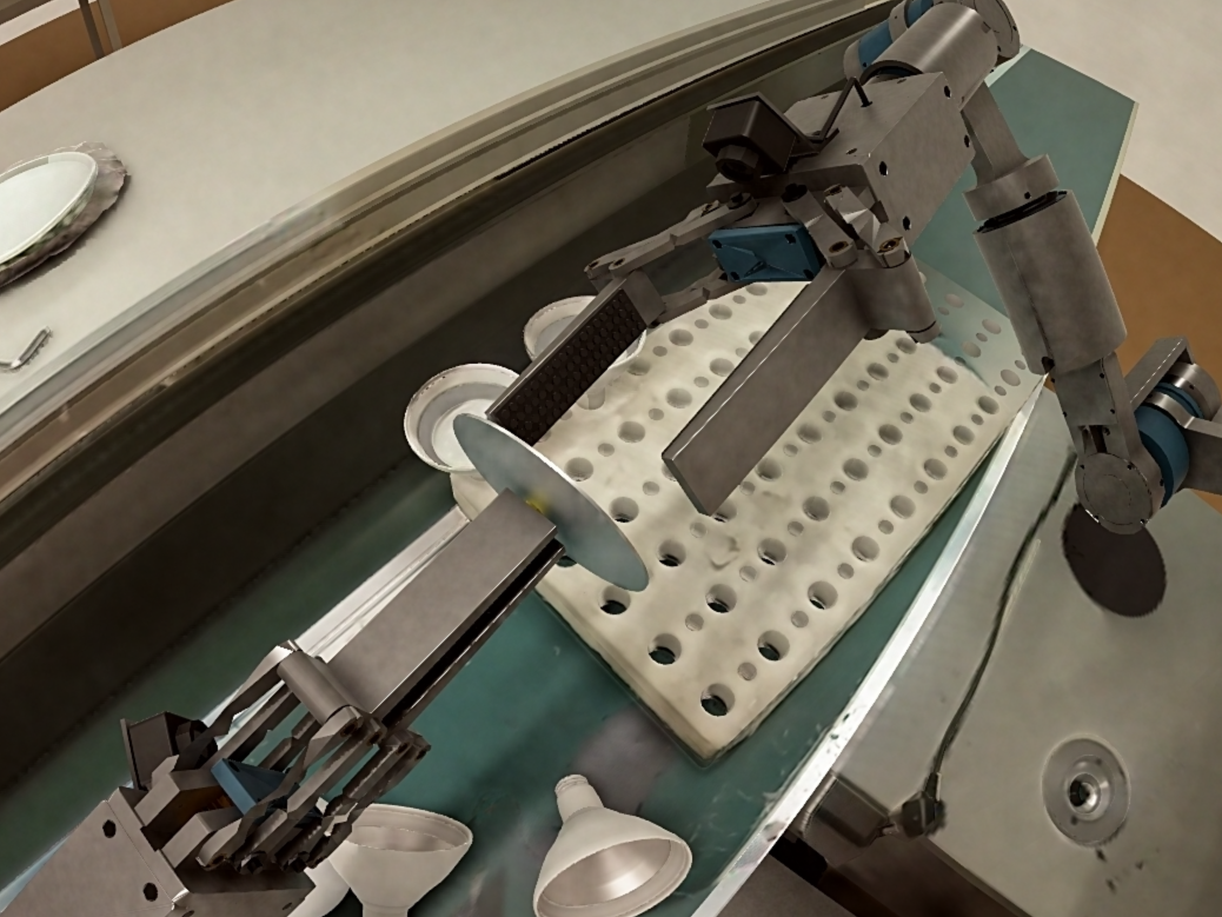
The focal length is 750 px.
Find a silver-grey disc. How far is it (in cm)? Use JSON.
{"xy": [513, 470], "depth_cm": 22.3}
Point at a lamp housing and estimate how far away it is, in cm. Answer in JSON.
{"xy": [645, 862], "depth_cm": 50.8}
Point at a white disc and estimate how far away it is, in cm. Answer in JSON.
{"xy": [35, 204], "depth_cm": 36.7}
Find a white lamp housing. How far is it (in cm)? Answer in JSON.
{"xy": [392, 869], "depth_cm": 44.0}
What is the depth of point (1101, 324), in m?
0.346
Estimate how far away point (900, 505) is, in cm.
70.4
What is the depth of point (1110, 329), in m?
0.346
